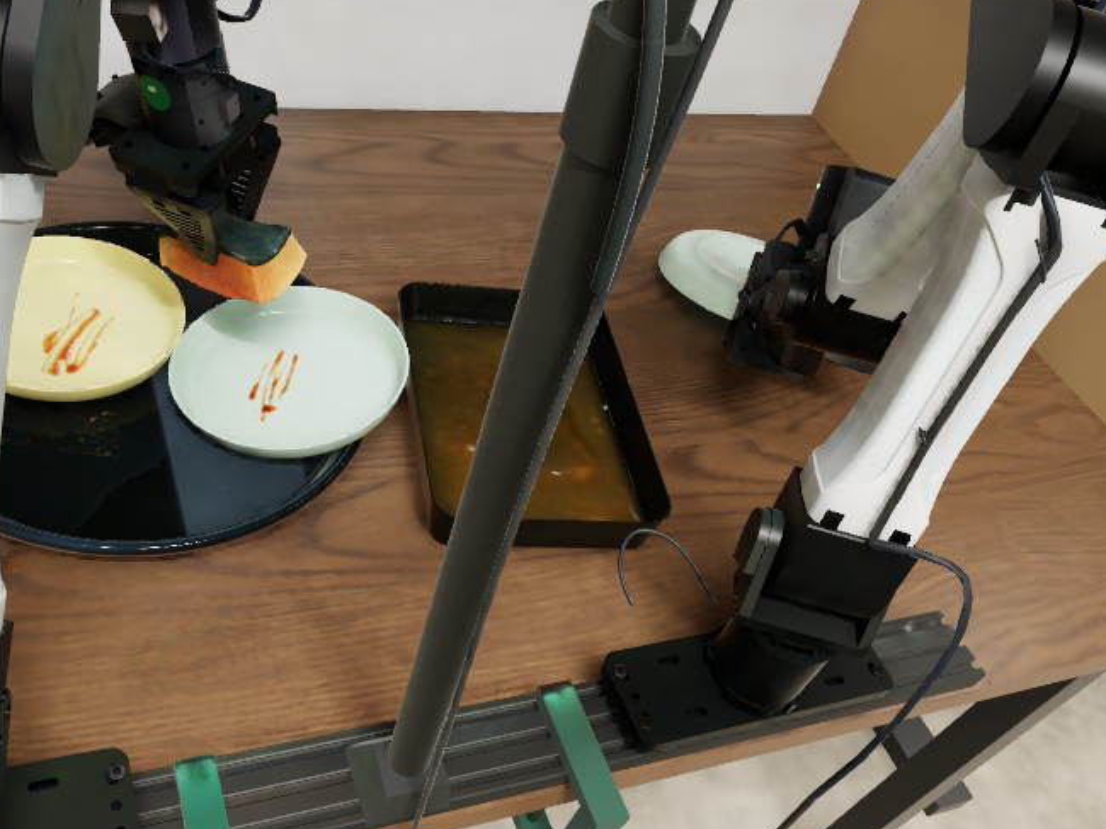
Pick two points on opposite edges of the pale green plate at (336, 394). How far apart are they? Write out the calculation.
True size ≈ 18.5 cm
Edges: (168, 371), (407, 371)
Size in pixels = 407 − 168 = 239 px
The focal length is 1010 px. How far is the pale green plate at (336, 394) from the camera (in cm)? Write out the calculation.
Distance = focal length × true size / size in pixels = 1010 × 18.5 / 239 = 78.2 cm
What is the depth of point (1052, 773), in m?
1.670
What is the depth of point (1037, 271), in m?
0.457
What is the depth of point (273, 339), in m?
0.824
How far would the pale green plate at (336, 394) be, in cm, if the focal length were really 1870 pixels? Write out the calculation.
Distance = focal length × true size / size in pixels = 1870 × 18.5 / 239 = 144.7 cm
